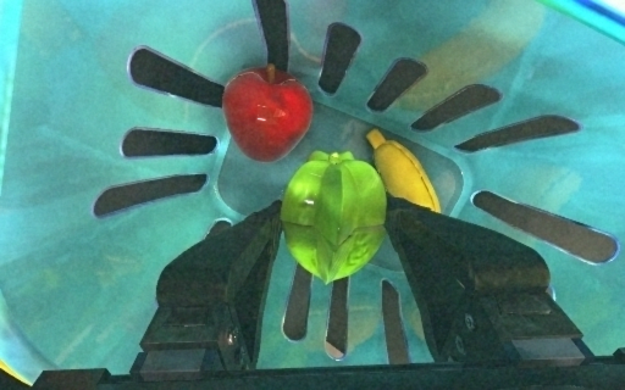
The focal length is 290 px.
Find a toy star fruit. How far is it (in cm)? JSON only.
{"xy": [350, 189], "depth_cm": 12.0}
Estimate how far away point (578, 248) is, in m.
0.220
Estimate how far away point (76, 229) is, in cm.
12.0
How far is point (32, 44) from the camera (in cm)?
7.9
